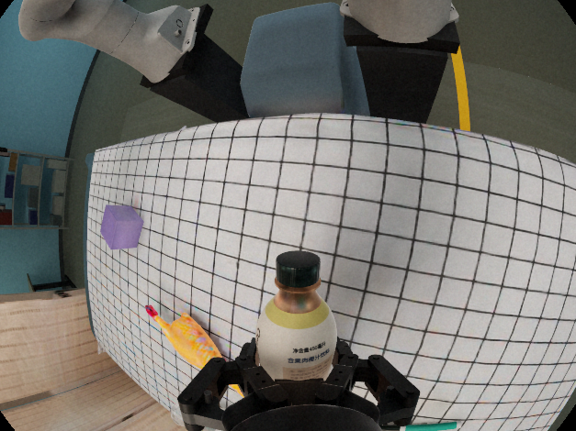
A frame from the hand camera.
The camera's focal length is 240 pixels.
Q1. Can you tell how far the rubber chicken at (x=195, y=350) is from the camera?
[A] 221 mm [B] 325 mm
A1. B

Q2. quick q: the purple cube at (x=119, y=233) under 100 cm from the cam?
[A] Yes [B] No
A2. A

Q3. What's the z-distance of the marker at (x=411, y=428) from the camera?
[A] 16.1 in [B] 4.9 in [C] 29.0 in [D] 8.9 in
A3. D

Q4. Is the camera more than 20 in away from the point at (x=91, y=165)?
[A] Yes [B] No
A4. A

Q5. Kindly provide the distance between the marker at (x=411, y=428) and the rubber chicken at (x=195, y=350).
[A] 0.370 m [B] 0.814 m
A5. A

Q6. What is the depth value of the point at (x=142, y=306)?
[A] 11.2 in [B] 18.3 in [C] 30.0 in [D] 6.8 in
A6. B

